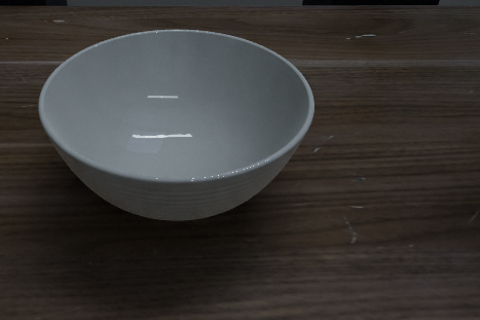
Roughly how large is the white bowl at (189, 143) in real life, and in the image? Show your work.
Real size ≈ 13.0 cm
Edges: (42, 125), (310, 125)
Size in the image = 310 - 42 = 268 px
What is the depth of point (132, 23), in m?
0.497
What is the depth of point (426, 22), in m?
0.506
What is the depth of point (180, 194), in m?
0.237
